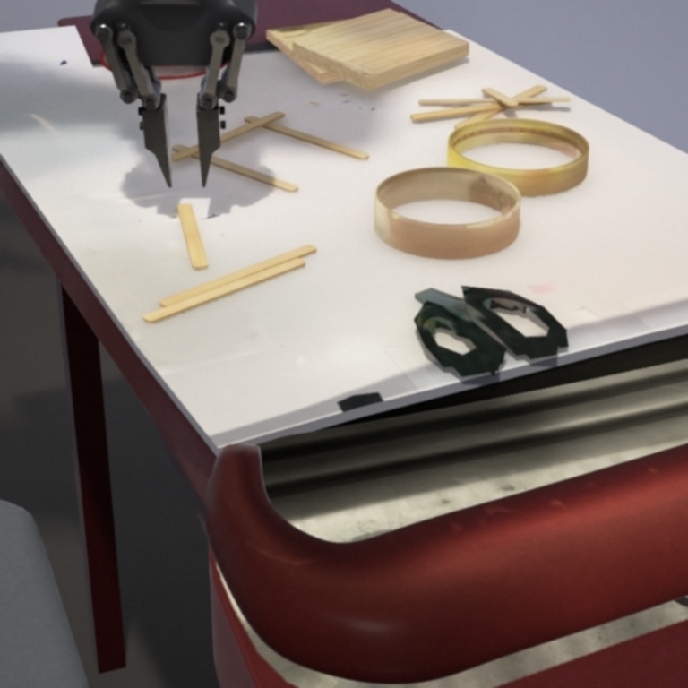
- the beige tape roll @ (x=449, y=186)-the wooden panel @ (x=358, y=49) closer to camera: the beige tape roll
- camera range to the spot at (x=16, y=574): 134.9 centimetres
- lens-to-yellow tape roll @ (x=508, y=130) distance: 105.7 centimetres
